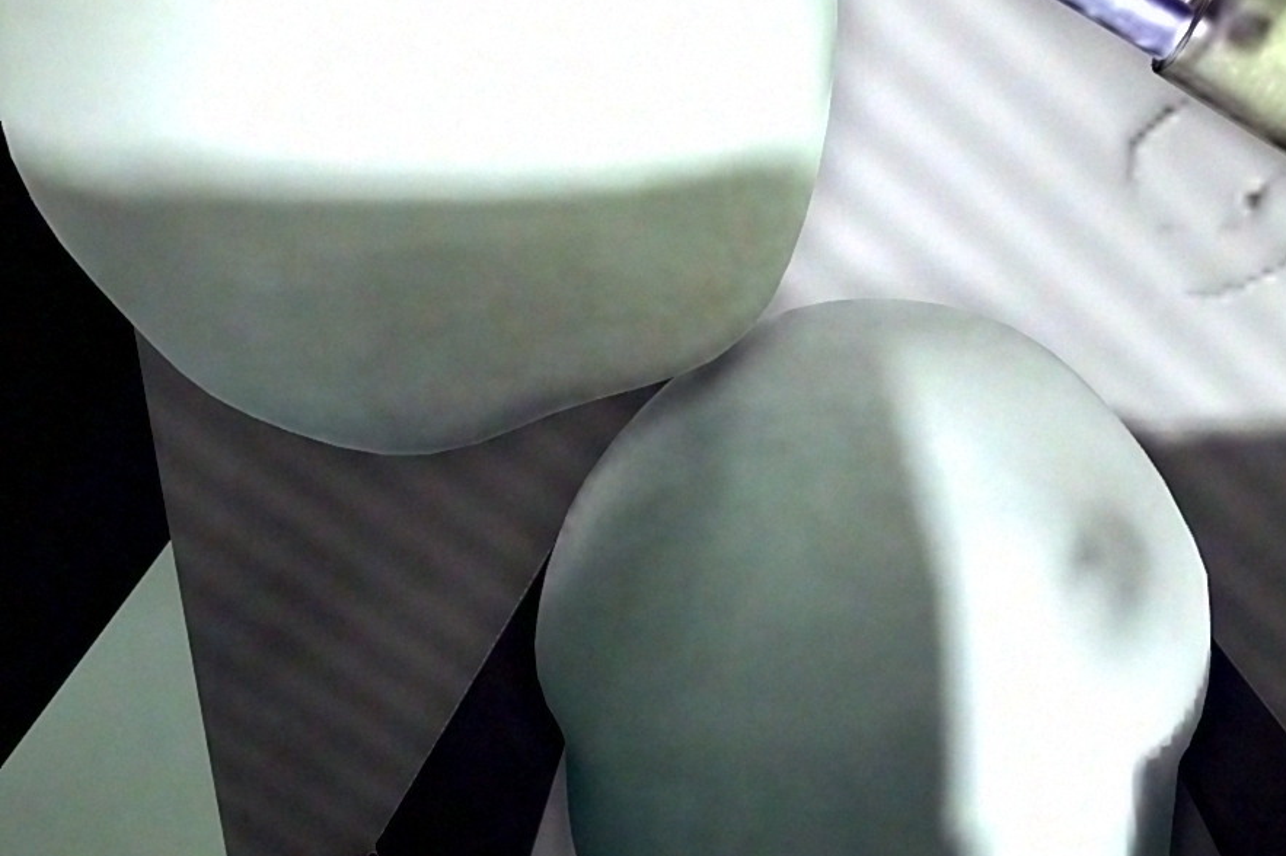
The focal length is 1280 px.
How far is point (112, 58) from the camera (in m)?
0.08
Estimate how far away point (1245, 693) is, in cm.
9.8
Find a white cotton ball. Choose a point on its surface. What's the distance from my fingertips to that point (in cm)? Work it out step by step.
Where the fingertips would meet: at (827, 553), depth ~ 11.9 cm
White cotton ball: at (943, 814), depth ~ 8.5 cm
Forward = object depth - fingertip depth = 8.5 - 11.9 = -3.4 cm
Right of the fingertips ~ 0.6 cm
Down from the fingertips ~ 1.0 cm
Total distance = sqrt(forward**2 + right**2 + down**2) = sqrt((-3.4)**2 + 0.6**2 + 1.0**2) = 3.6 cm
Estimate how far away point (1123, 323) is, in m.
0.13
